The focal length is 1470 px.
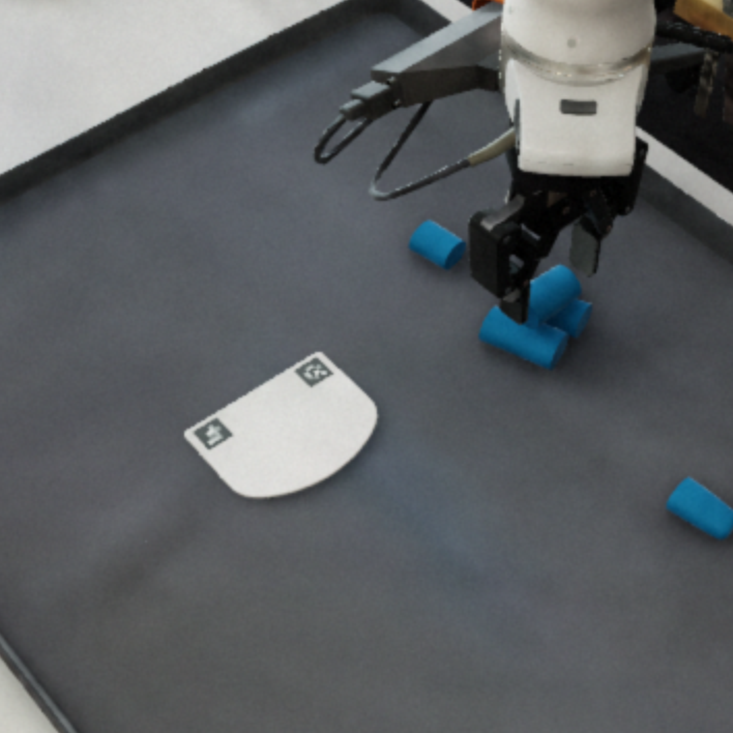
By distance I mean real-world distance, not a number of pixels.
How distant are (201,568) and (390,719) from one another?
0.162 meters

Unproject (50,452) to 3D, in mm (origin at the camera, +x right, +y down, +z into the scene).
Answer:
(-216, 59, 1019)

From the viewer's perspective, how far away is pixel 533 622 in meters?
0.930

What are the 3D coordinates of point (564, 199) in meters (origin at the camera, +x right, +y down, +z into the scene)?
(0.125, -0.105, 0.925)

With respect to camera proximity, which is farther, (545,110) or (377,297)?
(377,297)

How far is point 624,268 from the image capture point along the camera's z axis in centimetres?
112.3

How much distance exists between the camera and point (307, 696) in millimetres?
900

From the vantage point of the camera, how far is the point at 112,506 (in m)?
0.989

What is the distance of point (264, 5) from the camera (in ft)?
4.392

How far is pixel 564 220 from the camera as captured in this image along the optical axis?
0.934 meters

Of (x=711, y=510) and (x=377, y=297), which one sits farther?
(x=377, y=297)

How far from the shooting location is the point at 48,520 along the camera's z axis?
3.228 ft

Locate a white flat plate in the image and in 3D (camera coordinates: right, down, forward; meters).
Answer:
(268, 450), at (-0.067, 0.057, 1.014)

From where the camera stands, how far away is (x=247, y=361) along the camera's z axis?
1069 mm

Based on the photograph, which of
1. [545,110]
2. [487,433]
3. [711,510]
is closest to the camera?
[545,110]

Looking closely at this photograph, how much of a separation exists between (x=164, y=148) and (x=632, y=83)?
500 mm

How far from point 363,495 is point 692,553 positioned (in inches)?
8.70

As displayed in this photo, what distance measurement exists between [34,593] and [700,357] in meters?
0.494
